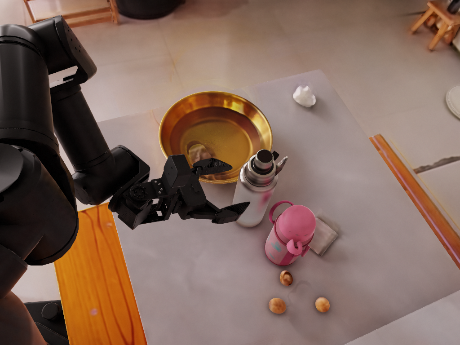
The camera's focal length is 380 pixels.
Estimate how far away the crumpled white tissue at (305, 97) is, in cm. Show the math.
Real size ≈ 7.4 cm
Edge pixels: (296, 88), (313, 105)
Size in pixels = sqrt((313 - 296)^2 + (105 - 88)^2) = 24 px
Distance from the camera = focal length * real size / size in pixels = 380 * 7.4 / 24 = 117.2 cm
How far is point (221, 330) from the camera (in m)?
0.86
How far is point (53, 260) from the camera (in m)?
0.45
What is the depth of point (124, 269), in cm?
121.1
